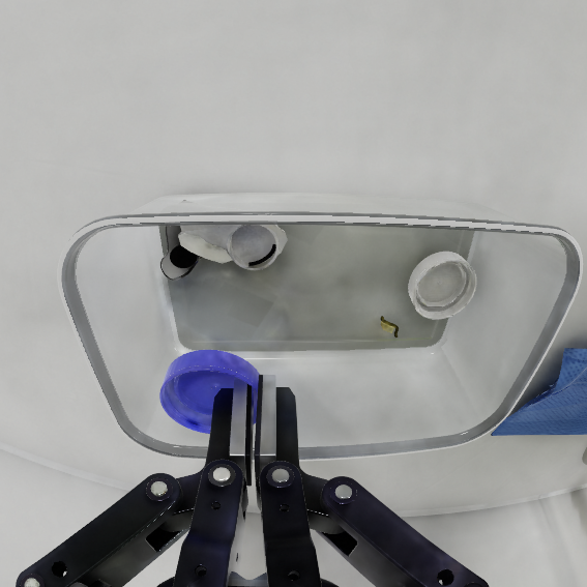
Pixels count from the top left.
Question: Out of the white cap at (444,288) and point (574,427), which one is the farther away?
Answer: Point (574,427)

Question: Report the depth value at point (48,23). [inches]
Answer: 3.4 inches

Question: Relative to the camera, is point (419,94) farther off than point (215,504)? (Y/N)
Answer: Y

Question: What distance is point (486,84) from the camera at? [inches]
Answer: 4.4 inches

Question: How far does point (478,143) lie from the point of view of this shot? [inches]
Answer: 4.9 inches

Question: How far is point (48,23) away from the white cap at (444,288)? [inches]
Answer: 7.9 inches

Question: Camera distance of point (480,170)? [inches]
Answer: 5.2 inches

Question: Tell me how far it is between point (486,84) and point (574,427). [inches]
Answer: 12.2 inches

